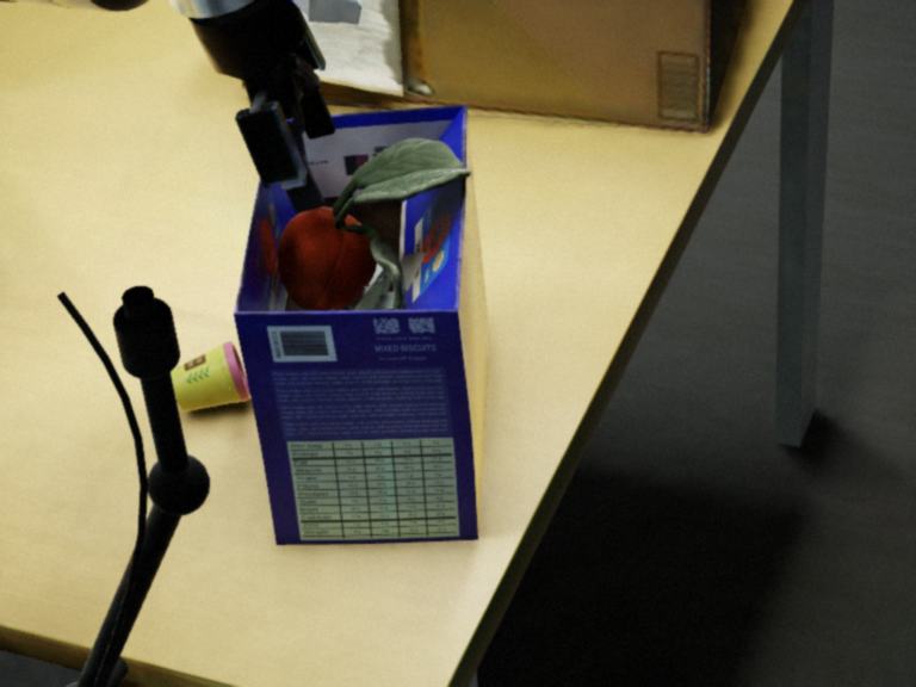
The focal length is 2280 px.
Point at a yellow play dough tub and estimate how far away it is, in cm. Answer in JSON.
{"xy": [206, 390], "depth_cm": 187.5}
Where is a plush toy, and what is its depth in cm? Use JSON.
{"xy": [339, 267], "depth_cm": 172.5}
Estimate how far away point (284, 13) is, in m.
1.607
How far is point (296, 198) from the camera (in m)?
1.670
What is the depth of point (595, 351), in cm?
191.9
